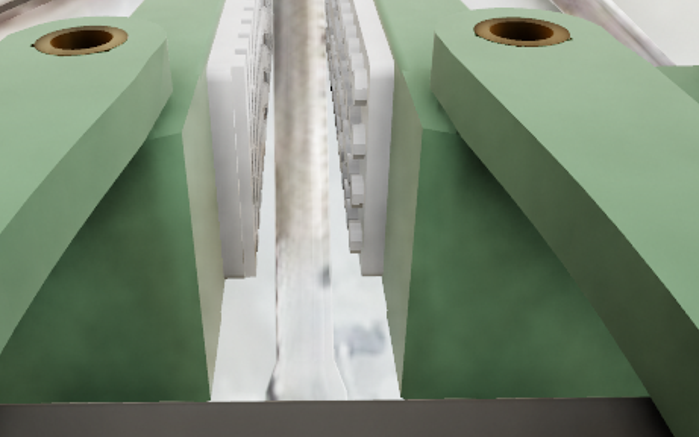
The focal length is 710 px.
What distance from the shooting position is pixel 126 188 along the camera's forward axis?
0.146 ft

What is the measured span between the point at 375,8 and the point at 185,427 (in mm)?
54

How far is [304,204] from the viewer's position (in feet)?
0.37

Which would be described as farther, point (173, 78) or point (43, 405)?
point (173, 78)

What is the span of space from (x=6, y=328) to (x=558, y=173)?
0.077 feet

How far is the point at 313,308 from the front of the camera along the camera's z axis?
11.0 cm

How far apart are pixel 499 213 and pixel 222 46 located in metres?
0.03

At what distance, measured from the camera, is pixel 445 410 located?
0.084ft

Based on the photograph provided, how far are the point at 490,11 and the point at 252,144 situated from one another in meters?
0.03

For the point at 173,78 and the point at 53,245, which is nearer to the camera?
the point at 53,245

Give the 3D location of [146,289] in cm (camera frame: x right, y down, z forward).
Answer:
(-1.4, 0.5, 4.9)

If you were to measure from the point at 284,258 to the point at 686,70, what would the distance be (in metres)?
0.07

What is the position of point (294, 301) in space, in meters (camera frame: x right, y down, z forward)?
(-0.009, 0.013, 0.110)

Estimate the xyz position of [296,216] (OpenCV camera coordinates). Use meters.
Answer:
(-0.009, 0.000, 0.112)

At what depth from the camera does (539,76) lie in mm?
40

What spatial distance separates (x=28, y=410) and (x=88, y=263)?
24 mm

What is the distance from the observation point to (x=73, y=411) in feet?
0.08

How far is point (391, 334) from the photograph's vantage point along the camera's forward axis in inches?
2.45

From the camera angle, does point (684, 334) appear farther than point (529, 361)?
No

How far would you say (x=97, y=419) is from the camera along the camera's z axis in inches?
0.97

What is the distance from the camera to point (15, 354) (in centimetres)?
5.1
